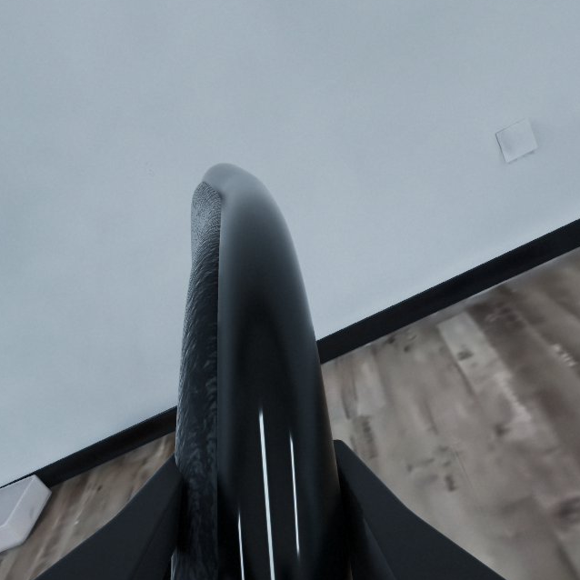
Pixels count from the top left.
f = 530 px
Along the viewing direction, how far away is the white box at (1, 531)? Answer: Approx. 62.7 inches.
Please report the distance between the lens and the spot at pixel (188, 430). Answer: Approx. 3.8 inches.
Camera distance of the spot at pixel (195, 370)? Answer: Approx. 4.1 inches.
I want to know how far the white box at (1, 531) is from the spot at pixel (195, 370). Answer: Approx. 72.9 inches.
